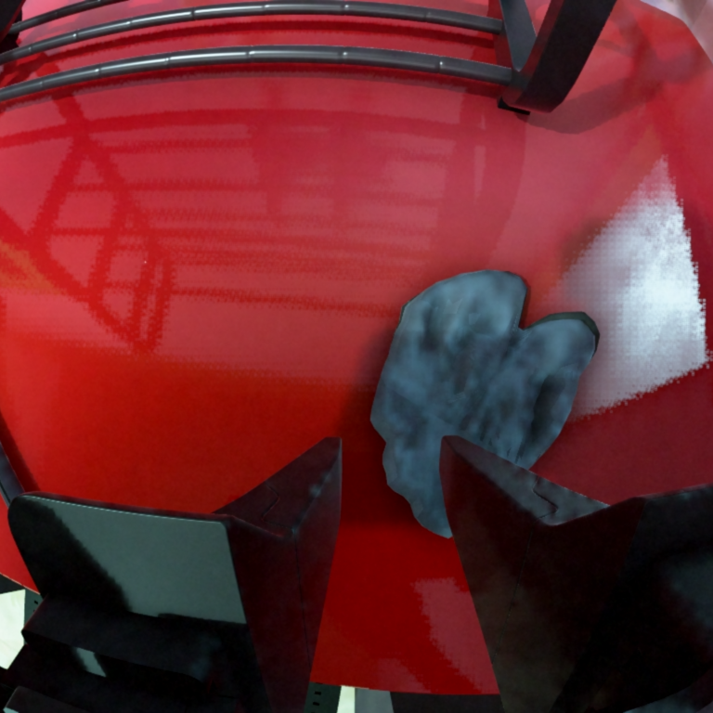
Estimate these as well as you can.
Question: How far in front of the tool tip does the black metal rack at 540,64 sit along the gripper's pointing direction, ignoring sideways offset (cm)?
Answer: 7.3 cm

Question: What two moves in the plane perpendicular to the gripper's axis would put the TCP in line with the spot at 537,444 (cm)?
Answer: Right by 5.5 cm, then down by 1.4 cm

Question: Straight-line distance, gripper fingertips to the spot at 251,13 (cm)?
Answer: 27.3 cm

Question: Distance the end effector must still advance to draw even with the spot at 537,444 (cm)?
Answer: 3.1 cm

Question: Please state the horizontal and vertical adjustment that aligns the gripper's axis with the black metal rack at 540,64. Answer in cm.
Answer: Right by 6.9 cm, then up by 13.4 cm

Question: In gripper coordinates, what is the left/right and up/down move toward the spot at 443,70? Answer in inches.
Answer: Right by 1.4 in, then up by 5.7 in

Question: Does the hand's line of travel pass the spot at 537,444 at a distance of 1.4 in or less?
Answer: No

